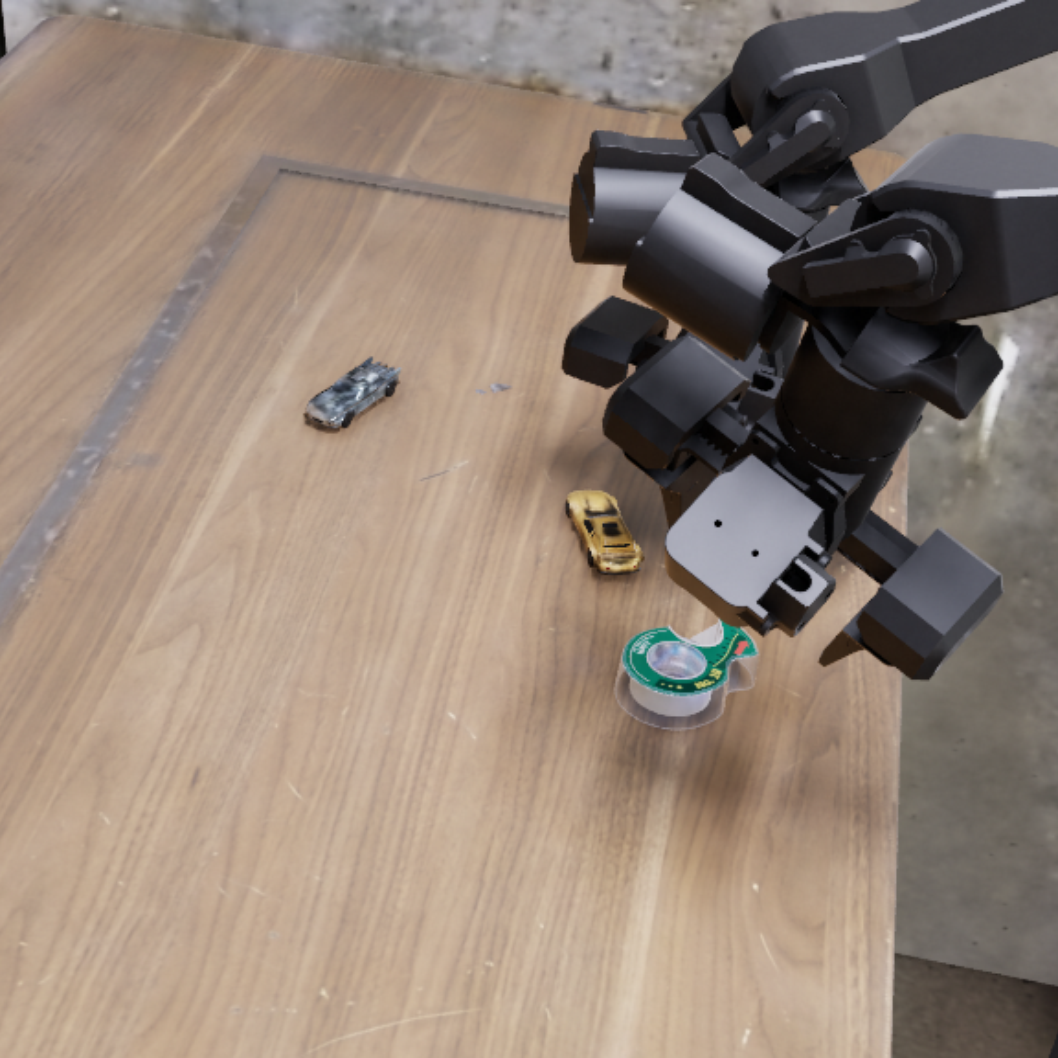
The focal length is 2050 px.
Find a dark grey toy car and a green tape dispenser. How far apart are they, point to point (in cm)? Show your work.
Dark grey toy car: at (357, 390), depth ≈ 124.6 cm
Green tape dispenser: at (686, 697), depth ≈ 102.3 cm
Gap across the image ≈ 25.0 cm
Depth gap = 124.6 - 102.3 = 22.3 cm
Straight-line distance = √(gap across the image² + depth gap²) = √(25.0² + 22.3²) = 33.5 cm
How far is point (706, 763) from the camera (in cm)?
101.6
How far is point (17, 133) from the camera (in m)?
1.530
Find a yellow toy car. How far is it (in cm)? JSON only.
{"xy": [599, 537], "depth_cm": 114.1}
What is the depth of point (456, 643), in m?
1.074
